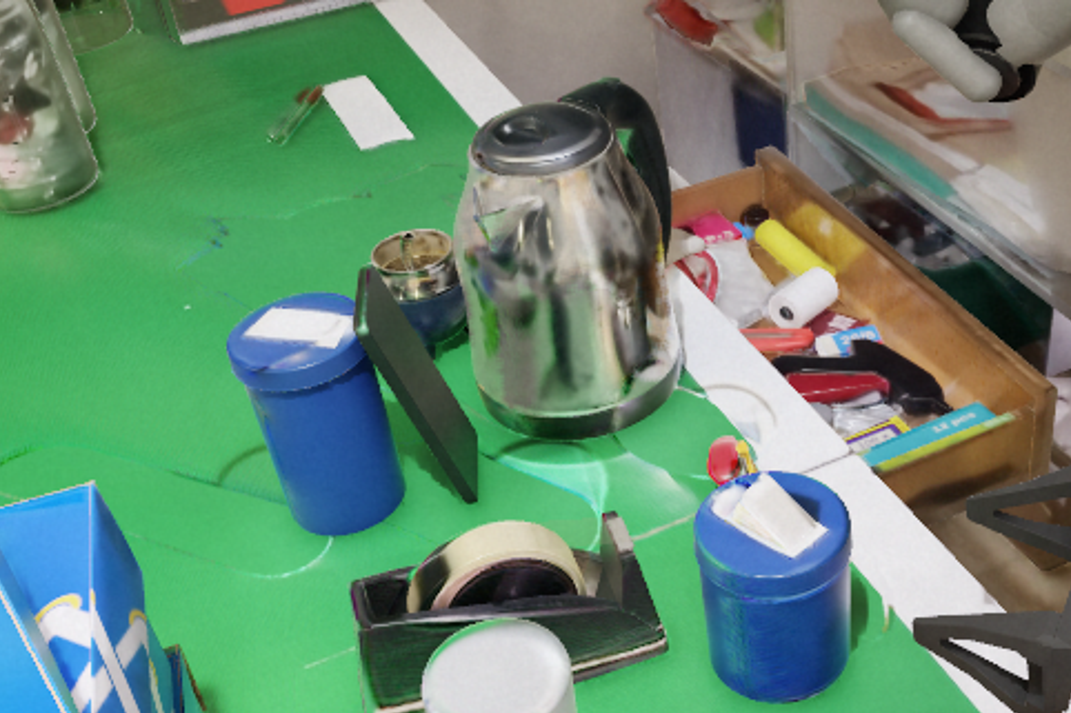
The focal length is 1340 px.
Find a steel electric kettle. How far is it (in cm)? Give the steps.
Pixel: (581, 343)
Edge pixels: (556, 100), (573, 439)
Size in pixels = sqrt((573 - 556)**2 + (439 - 100)**2) = 339 px
True size ~ 23.9 cm
Depth = focal length * true size / size in pixels = 1340 * 23.9 / 339 = 94.5 cm
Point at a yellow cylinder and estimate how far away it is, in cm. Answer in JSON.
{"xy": [769, 240], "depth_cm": 134.5}
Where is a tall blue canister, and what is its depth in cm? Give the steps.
Pixel: (345, 494)
Edge pixels: (273, 466), (392, 433)
Size in pixels = sqrt((392 - 273)**2 + (466 - 433)**2) = 123 px
True size ~ 8.1 cm
Depth = focal length * true size / size in pixels = 1340 * 8.1 / 123 = 88.2 cm
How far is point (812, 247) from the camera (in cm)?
131.3
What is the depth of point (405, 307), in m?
1.032
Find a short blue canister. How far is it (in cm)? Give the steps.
Pixel: (787, 647)
Edge pixels: (706, 638), (848, 631)
Size in pixels = sqrt((848 - 706)**2 + (638 - 631)**2) = 142 px
True size ~ 8.1 cm
Depth = focal length * true size / size in pixels = 1340 * 8.1 / 142 = 76.4 cm
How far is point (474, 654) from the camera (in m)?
0.627
